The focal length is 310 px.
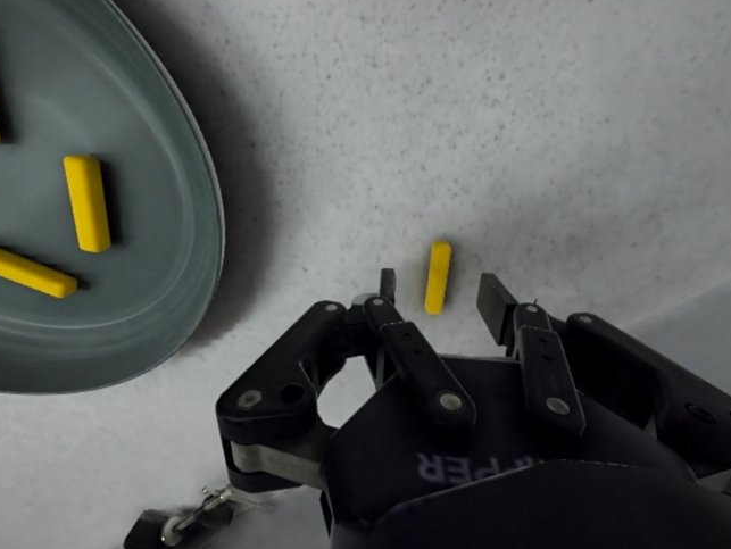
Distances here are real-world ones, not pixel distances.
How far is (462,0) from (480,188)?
9.4 centimetres

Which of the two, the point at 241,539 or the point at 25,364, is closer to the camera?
the point at 25,364

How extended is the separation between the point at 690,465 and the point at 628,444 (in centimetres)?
1.8

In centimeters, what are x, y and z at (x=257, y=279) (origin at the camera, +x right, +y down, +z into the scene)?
(-7.1, 0.2, 21.2)

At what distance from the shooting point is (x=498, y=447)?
69 mm

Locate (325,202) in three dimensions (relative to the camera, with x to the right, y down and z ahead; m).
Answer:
(-0.023, -0.045, 0.187)

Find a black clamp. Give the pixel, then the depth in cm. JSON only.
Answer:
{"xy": [202, 526], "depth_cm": 31.3}

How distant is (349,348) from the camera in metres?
0.12

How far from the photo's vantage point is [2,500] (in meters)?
0.32

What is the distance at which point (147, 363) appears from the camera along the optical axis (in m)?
0.20

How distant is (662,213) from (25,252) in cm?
40.4

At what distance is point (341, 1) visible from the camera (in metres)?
0.14

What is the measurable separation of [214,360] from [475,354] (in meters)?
0.20

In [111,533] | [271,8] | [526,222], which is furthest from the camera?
[111,533]

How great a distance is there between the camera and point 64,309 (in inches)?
8.58

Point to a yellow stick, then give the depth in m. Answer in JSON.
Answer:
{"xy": [438, 282], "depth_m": 0.200}

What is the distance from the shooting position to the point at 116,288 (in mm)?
210

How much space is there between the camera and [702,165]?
0.17 meters
